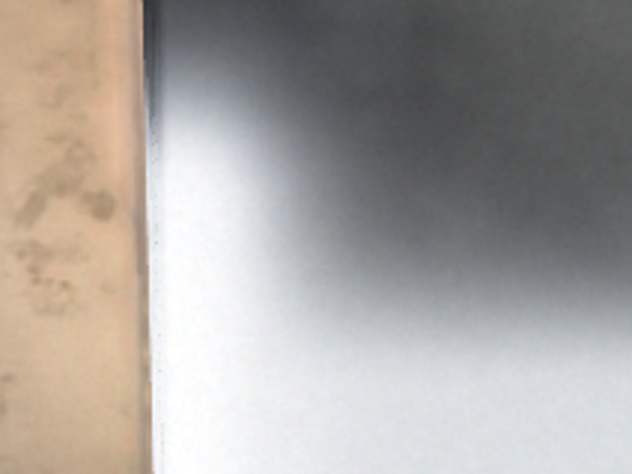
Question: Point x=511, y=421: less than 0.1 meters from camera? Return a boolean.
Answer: False

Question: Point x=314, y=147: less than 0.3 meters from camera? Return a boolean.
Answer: True

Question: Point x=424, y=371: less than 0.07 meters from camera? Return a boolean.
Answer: False

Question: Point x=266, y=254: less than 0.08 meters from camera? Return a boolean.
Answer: False

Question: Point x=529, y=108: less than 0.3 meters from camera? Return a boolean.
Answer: True

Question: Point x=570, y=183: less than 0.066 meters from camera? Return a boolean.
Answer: False

